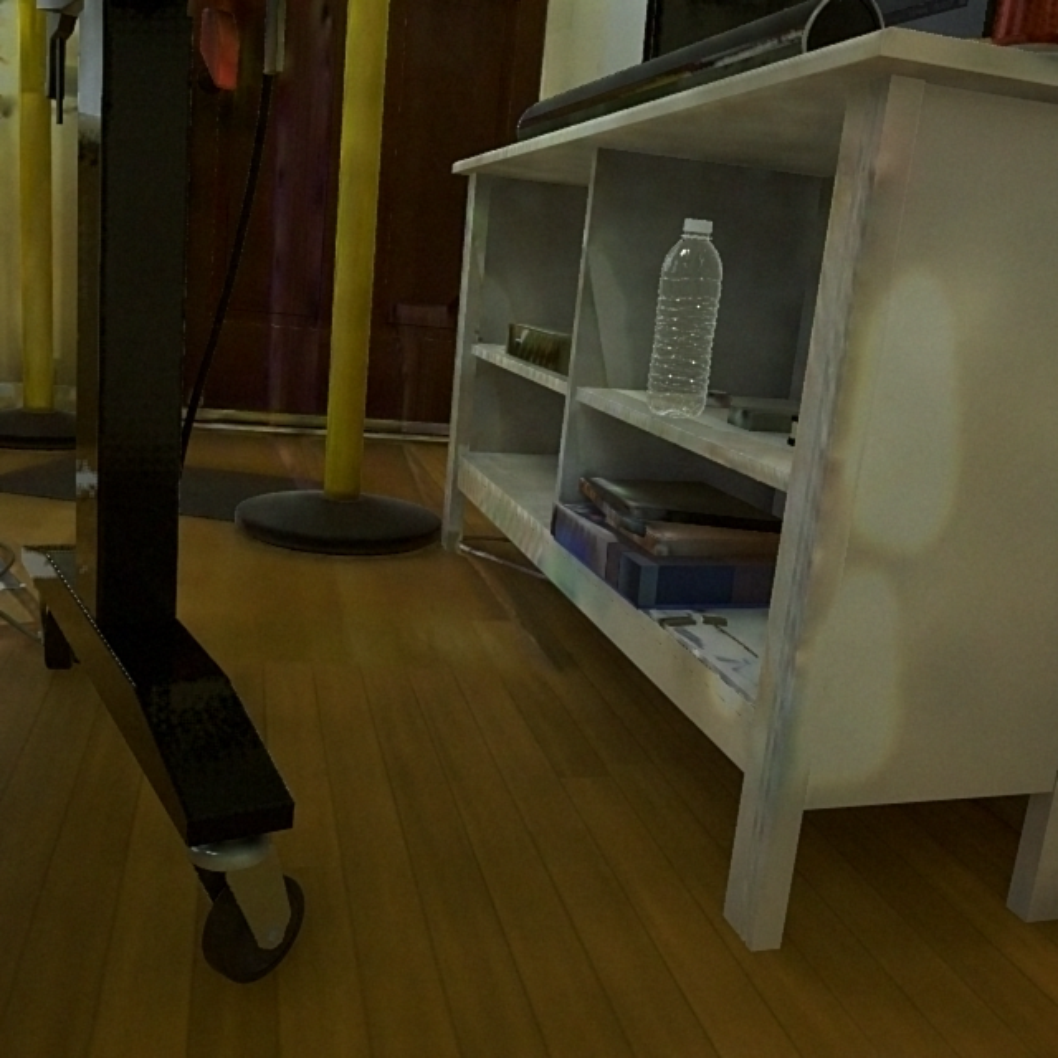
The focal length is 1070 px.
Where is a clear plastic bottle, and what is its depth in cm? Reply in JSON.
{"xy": [696, 265], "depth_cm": 103.9}
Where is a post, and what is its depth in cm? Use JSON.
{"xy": [339, 523], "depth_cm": 182.0}
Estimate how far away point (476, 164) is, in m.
1.63
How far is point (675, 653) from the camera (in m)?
1.00
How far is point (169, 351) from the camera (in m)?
0.84
